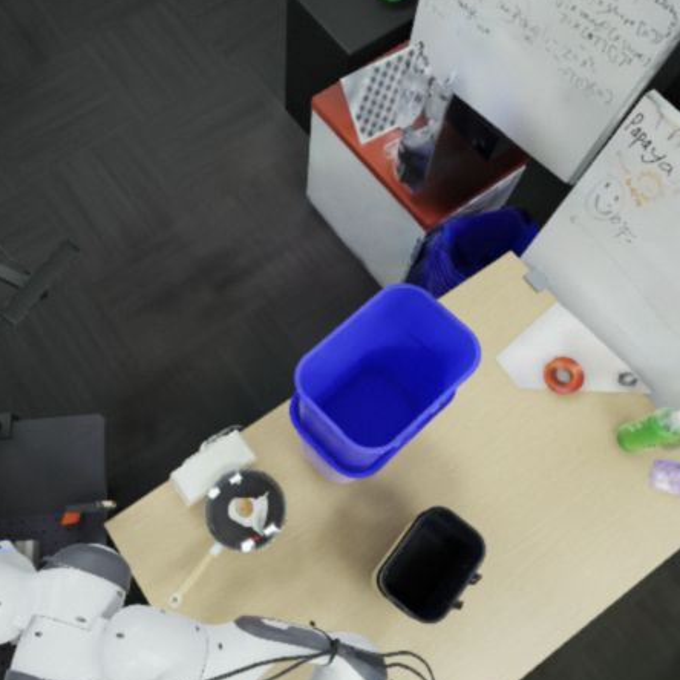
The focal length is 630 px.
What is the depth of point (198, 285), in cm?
236.4
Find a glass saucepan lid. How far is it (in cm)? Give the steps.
Pixel: (258, 509)
Edge pixels: (245, 467), (245, 552)
Span in pixels = 552 − 467 = 85 px
Real span ≈ 16.9 cm
Depth = focal length × real span ÷ span in pixels = 630 × 16.9 ÷ 85 = 125.3 cm
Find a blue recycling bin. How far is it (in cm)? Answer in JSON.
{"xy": [360, 382], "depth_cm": 132.2}
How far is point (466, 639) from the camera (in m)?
1.273
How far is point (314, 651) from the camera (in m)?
0.857
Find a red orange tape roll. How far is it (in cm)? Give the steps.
Pixel: (561, 363)
Edge pixels: (550, 361), (577, 388)
Span in pixels = √((577 − 550)² + (388 − 361)²) = 38 px
Real span ≈ 8.3 cm
Depth = focal length × real span ÷ span in pixels = 630 × 8.3 ÷ 38 = 137.6 cm
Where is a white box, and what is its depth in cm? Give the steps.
Pixel: (192, 474)
Edge pixels: (177, 490), (246, 442)
Span in pixels = √((246 − 177)² + (490 − 442)²) = 84 px
Real span ≈ 17.6 cm
Depth = focal length × real span ÷ span in pixels = 630 × 17.6 ÷ 84 = 132.0 cm
